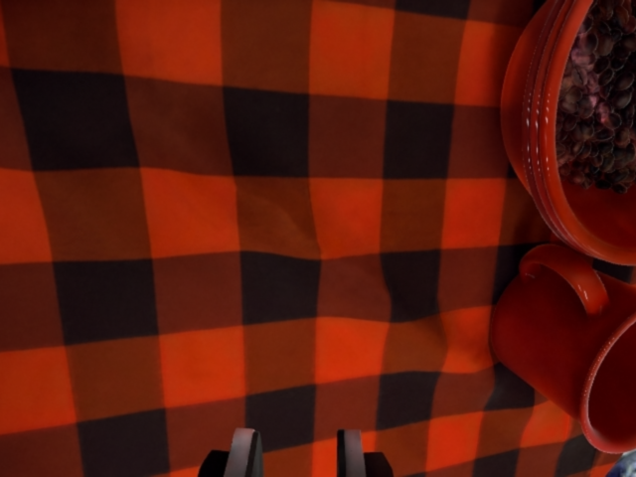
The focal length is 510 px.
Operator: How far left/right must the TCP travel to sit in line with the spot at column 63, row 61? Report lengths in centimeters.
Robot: left: 9.3
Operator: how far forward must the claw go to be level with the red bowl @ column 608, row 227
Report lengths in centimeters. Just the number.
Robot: 14.9
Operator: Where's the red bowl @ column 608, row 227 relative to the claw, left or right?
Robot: right
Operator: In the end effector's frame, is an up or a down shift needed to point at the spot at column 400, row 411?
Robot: down
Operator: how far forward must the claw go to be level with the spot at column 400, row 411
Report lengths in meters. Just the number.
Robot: 0.146
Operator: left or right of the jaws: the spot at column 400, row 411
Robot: right
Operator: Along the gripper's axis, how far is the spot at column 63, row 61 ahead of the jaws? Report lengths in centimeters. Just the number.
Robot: 9.7
